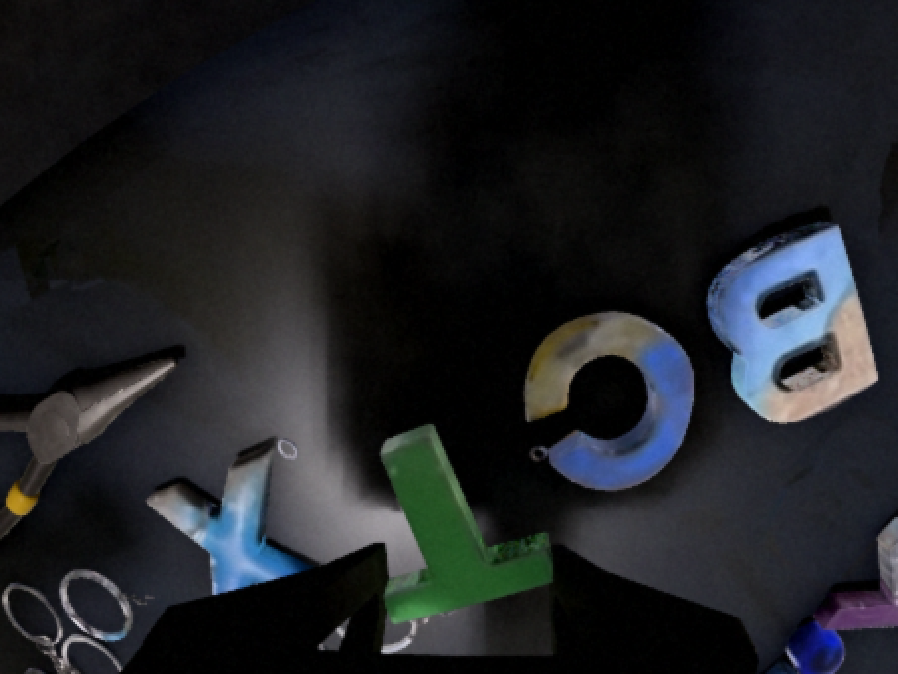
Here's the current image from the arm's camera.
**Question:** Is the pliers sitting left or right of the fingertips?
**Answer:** Left.

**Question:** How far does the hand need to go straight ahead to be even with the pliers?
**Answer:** 12 millimetres.

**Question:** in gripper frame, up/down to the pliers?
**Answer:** Up by 30 millimetres.

